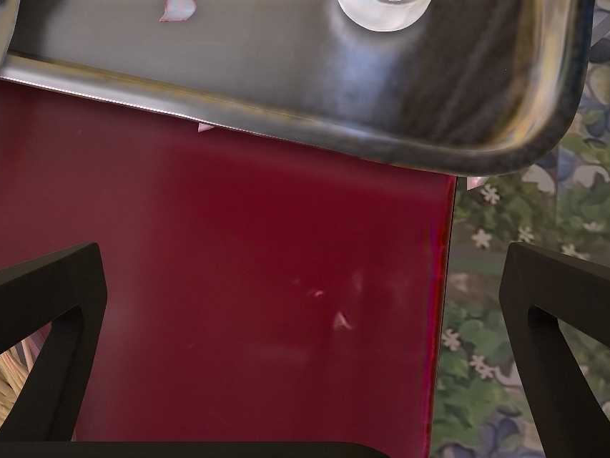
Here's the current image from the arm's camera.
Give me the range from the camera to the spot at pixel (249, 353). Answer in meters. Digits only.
0.232
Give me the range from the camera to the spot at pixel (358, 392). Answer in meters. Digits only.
0.232
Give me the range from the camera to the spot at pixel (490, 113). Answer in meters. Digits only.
0.254
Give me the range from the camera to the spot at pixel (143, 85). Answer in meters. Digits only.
0.231
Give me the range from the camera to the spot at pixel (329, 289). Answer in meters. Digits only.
0.238
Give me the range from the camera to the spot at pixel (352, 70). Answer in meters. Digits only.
0.254
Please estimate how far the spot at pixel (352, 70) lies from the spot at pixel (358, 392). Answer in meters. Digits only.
0.134
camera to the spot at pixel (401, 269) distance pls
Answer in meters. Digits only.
0.242
